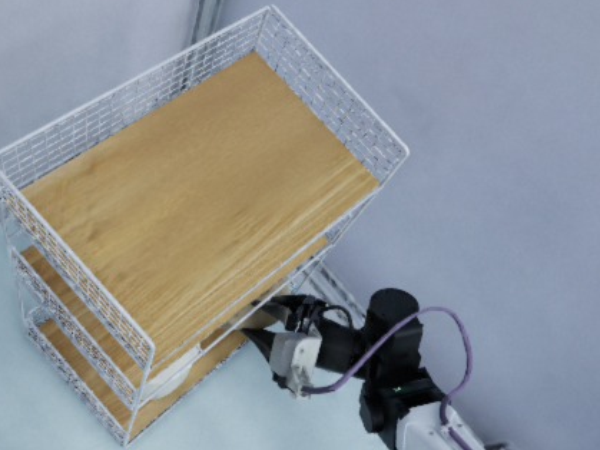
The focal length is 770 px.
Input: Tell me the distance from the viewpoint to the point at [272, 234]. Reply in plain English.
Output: Measured from the camera, the point at [272, 234] is 71.8 cm away.
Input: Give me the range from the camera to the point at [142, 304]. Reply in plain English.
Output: Along the camera's viewing axis, the point at [142, 304] is 66.1 cm out.
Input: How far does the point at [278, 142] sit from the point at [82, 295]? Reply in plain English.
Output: A straight line from the point at [82, 295] to the point at [278, 142] would be 23.7 cm long.
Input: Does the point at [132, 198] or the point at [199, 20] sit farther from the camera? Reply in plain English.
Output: Between the point at [199, 20] and the point at [132, 198], the one that lies farther from the camera is the point at [199, 20].
